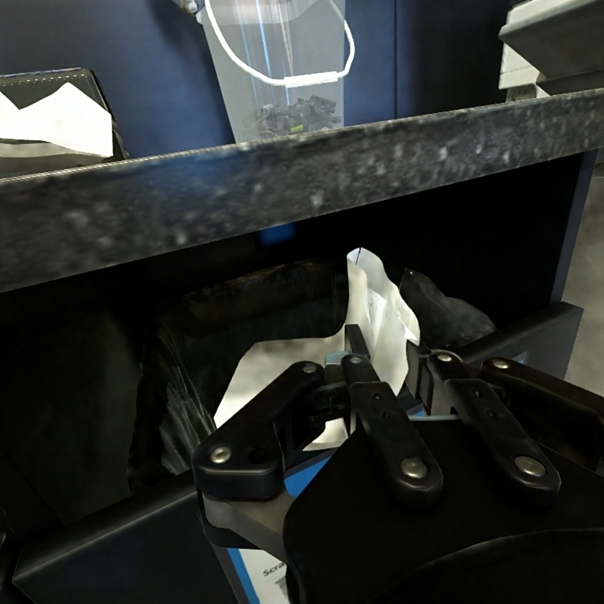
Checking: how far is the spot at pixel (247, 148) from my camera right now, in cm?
12

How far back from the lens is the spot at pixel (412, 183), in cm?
16

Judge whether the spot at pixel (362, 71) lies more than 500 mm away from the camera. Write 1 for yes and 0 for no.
1

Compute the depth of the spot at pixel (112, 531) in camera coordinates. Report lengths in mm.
181

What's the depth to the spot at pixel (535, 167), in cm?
29

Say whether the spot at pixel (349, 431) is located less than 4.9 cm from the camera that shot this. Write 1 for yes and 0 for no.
0

